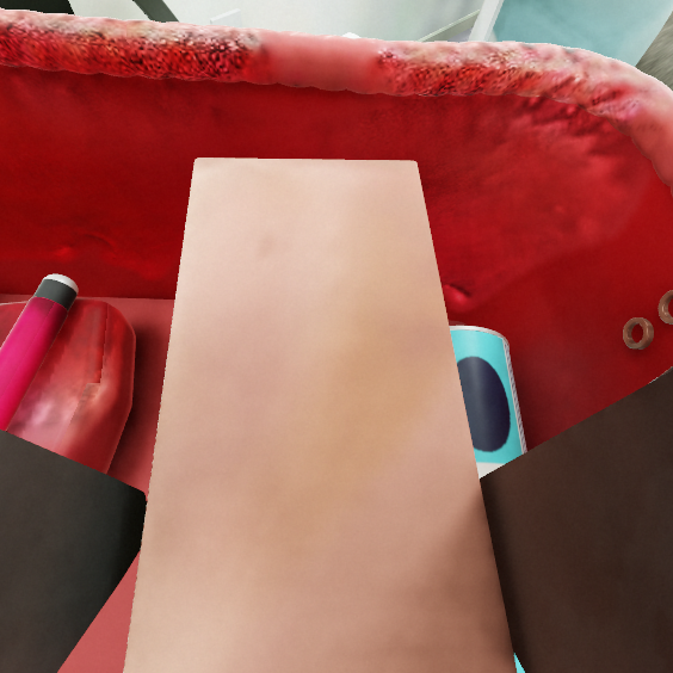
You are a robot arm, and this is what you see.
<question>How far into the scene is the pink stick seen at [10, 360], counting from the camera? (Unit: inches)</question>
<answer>6.7 inches.</answer>
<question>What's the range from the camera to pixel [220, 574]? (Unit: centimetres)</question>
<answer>6.9 centimetres.</answer>
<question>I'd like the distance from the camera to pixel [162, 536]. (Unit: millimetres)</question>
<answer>71 millimetres.</answer>
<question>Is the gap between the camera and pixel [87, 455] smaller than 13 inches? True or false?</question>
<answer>True.</answer>
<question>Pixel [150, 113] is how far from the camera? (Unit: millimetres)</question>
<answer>153 millimetres.</answer>
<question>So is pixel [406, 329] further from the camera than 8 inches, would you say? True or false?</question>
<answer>False.</answer>
